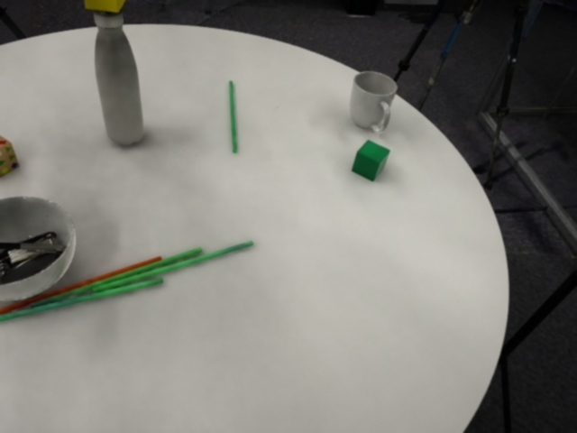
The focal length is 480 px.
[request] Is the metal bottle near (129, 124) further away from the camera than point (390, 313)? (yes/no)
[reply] Yes
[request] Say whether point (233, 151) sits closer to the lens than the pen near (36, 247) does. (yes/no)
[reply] No
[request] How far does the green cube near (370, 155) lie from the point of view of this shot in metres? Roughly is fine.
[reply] About 0.90 m
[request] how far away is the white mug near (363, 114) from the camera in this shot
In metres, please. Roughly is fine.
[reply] About 1.00 m
